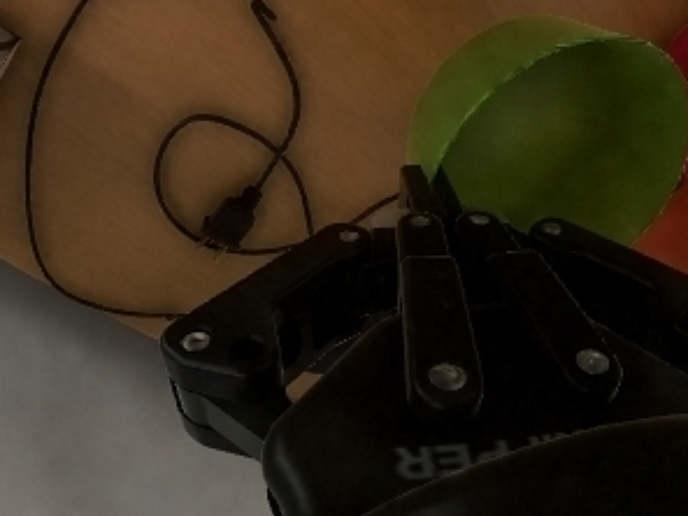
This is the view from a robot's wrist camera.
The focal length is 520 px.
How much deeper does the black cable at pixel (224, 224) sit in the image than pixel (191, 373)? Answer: Around 7.1 inches
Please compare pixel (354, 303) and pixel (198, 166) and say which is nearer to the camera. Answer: Pixel (354, 303)
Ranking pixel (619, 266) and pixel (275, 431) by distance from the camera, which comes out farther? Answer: Pixel (619, 266)
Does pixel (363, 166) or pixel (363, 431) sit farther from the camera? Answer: Pixel (363, 166)
